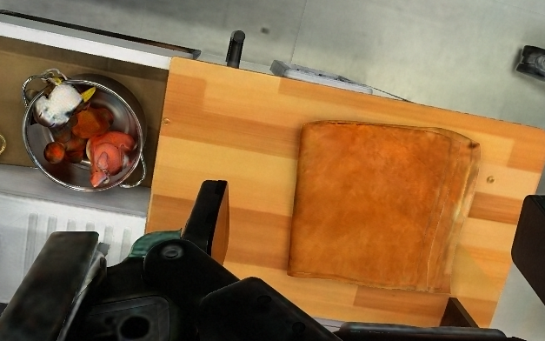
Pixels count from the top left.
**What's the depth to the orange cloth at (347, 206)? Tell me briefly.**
Around 546 mm.

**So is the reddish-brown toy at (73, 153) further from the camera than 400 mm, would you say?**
Yes.

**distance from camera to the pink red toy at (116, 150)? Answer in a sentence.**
Its depth is about 573 mm.

